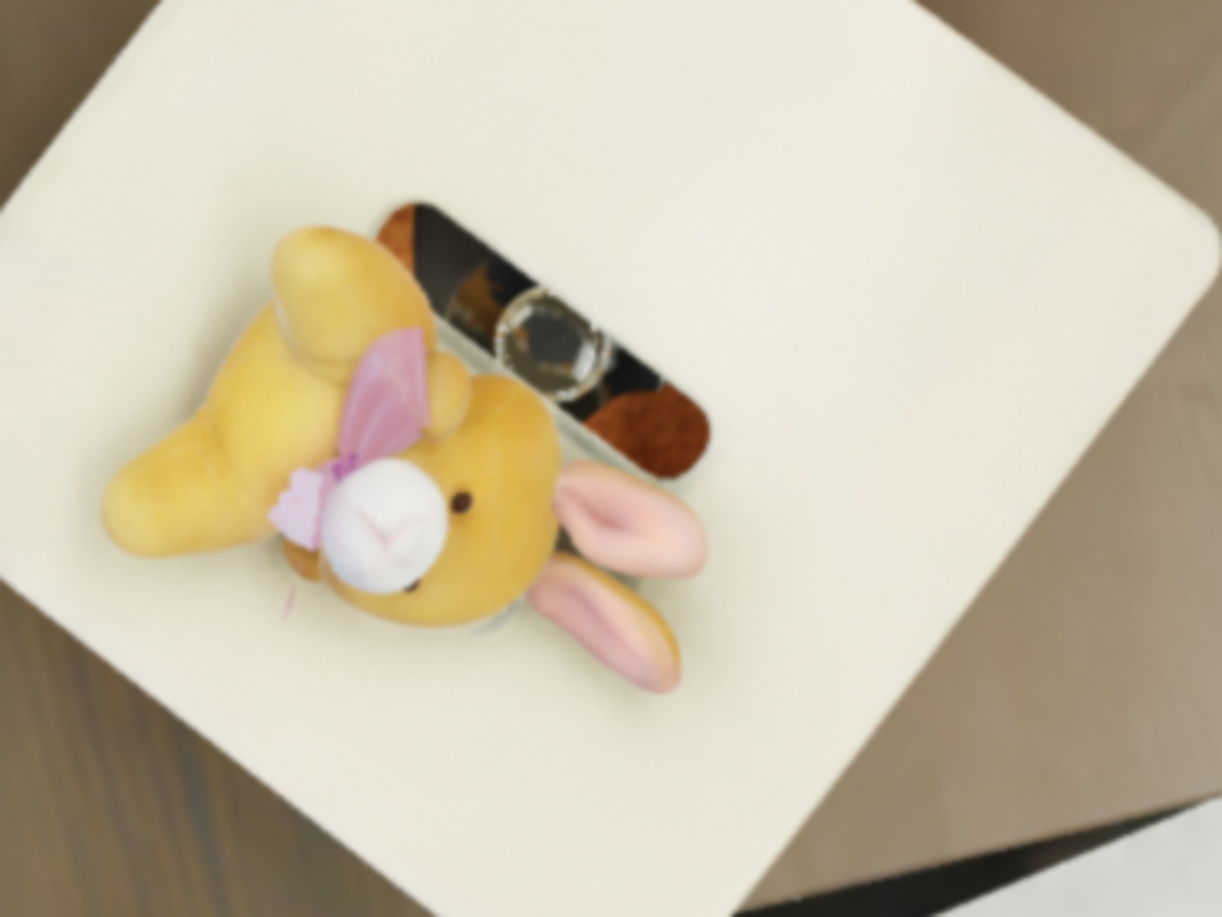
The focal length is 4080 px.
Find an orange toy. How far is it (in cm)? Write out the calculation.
Position in the image: (402, 451)
Edges: (210, 385), (696, 513)
Apparent size = √((696 − 210)² + (513 − 385)²) = 503 px
Physical size ≈ 7.2 cm
Depth = focal length × physical size ÷ apparent size = 4080 × 7.2 ÷ 503 = 58.4 cm
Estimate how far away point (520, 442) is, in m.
0.579
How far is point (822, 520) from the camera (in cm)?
59.8
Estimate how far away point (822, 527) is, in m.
0.598
